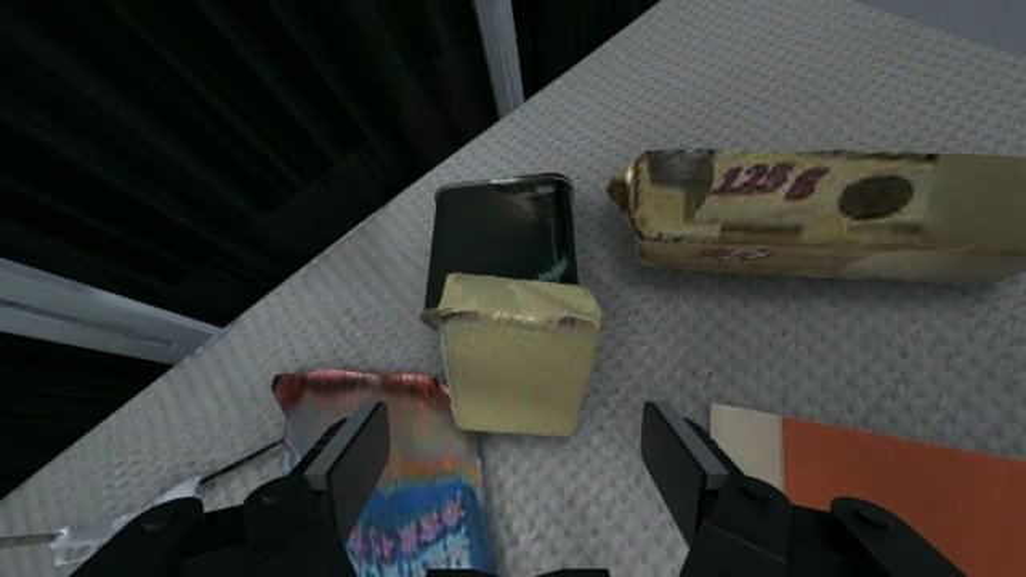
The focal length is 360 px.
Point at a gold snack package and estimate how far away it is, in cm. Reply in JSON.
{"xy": [675, 205], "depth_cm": 20.8}
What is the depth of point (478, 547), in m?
0.187
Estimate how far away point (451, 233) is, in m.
0.211
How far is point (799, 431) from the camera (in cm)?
19.2
